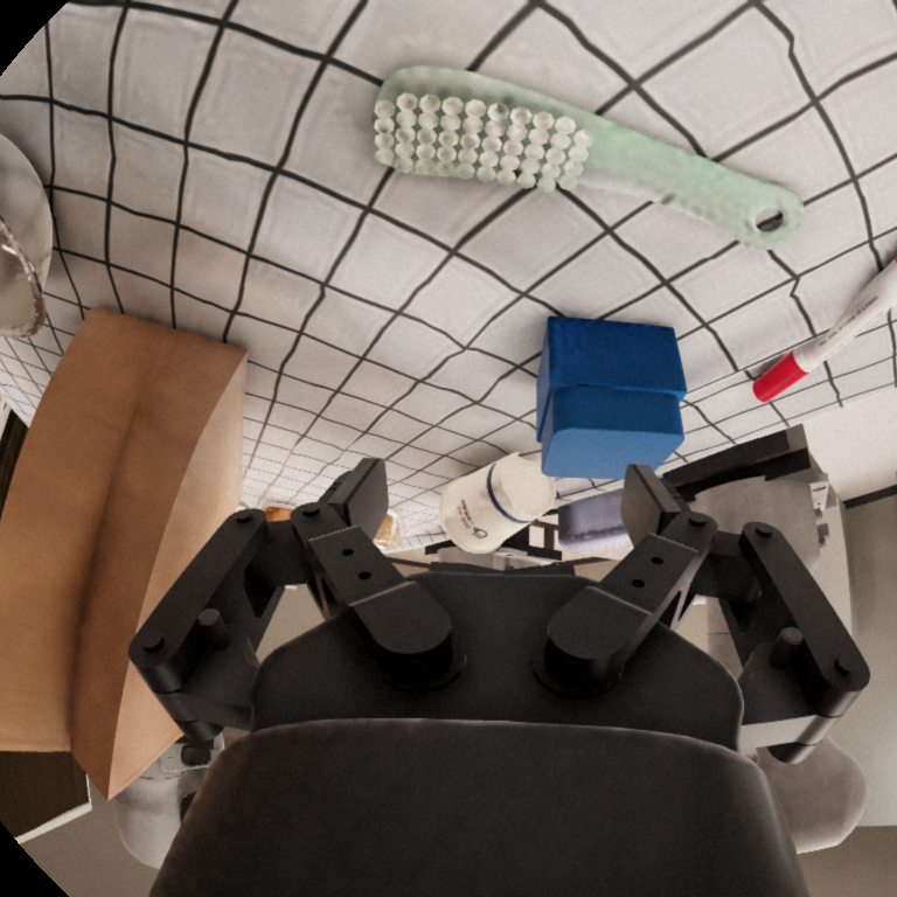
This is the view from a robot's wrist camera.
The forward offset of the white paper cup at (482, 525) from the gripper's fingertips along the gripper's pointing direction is 15.2cm.
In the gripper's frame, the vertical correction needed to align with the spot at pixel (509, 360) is 2.9cm up.
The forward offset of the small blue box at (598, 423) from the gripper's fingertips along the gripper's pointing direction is 2.3cm.
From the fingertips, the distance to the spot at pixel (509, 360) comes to 9.4cm.
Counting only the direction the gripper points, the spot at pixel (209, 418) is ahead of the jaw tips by 3.9cm.
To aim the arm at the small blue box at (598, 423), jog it 3.7cm right and 1.5cm up.
